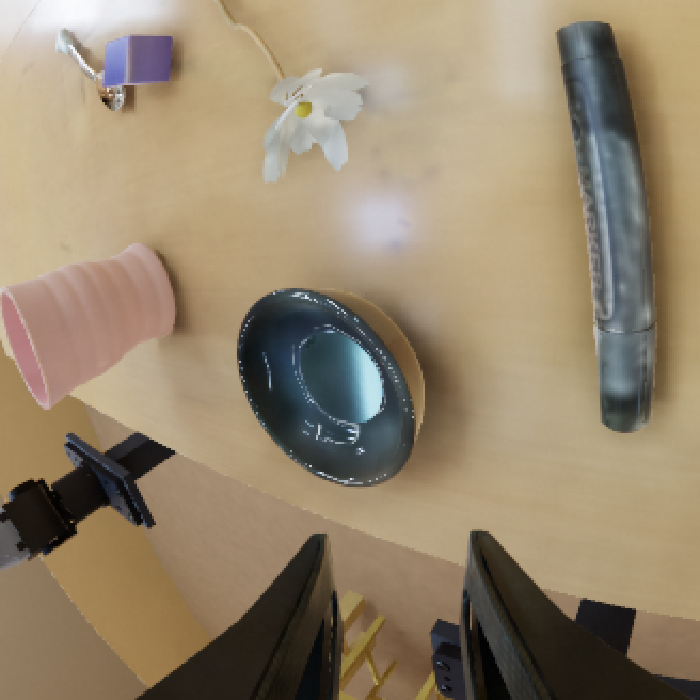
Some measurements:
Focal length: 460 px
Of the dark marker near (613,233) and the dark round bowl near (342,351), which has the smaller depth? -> That would be the dark marker.
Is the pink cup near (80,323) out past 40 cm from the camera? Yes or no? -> No
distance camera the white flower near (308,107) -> About 15.7 cm from the camera.
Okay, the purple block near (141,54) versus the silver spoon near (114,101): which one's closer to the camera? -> I'd say the purple block.
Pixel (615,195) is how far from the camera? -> Around 10.7 cm.
